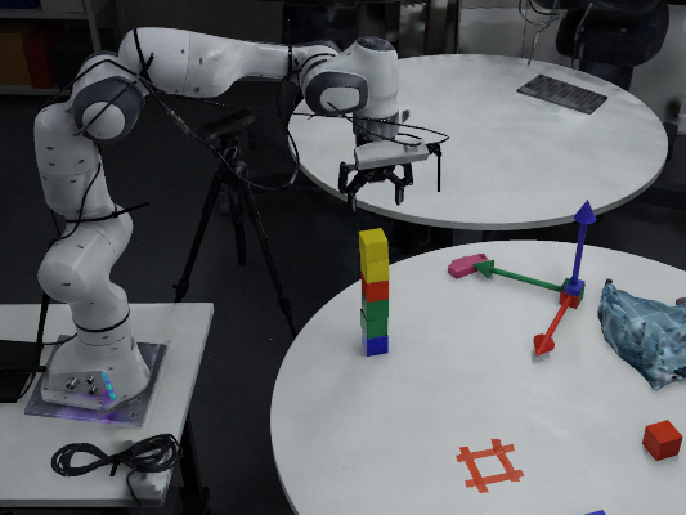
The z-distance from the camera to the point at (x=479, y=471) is six feet.
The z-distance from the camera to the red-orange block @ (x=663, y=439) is five feet.
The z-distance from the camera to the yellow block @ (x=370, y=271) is six feet.
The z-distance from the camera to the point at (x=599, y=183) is eight feet.
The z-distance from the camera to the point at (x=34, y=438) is six feet.
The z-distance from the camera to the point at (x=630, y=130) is nine feet.
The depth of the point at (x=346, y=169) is six feet.
